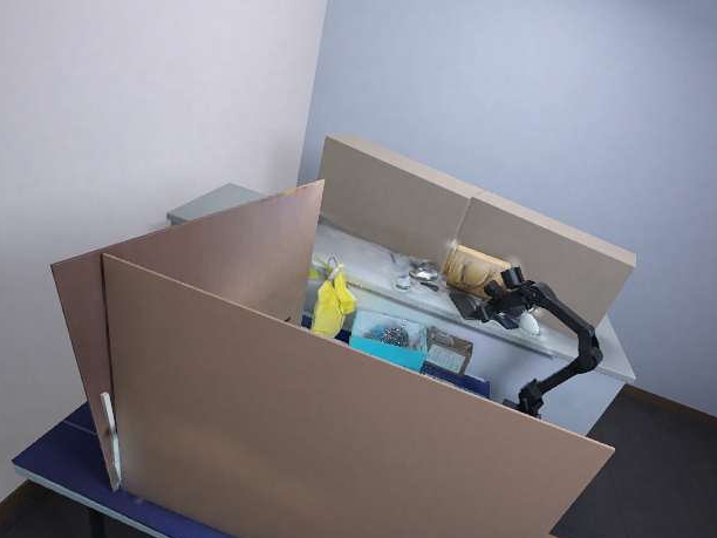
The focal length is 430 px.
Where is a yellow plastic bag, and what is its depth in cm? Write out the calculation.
Position in the image: (322, 320)
Edge pixels: (318, 292), (349, 312)
Size in pixels = sqrt((349 - 318)^2 + (312 - 292)^2) = 37 px
Real size ≈ 13.6 cm
Distance = focal length * real size / size in pixels = 430 * 13.6 / 37 = 158.1 cm
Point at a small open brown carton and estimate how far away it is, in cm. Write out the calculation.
Position in the image: (452, 362)
Edge pixels: (440, 369), (453, 336)
Size in pixels = sqrt((453 - 440)^2 + (369 - 336)^2) = 35 px
Real size ≈ 13.5 cm
Distance = focal length * real size / size in pixels = 430 * 13.5 / 35 = 165.9 cm
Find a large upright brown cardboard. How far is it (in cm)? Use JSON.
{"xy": [205, 445], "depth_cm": 82.5}
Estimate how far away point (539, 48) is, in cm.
232.8
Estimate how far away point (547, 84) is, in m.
2.394
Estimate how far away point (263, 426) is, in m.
0.759
